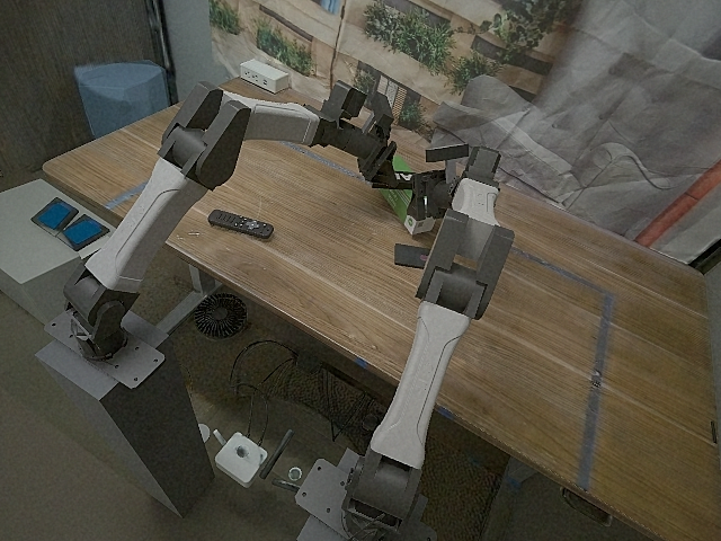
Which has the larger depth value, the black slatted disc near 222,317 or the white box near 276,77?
black slatted disc
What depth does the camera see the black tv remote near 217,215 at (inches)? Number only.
35.4
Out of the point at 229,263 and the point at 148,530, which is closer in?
point at 229,263
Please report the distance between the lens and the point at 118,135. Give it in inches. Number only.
41.6
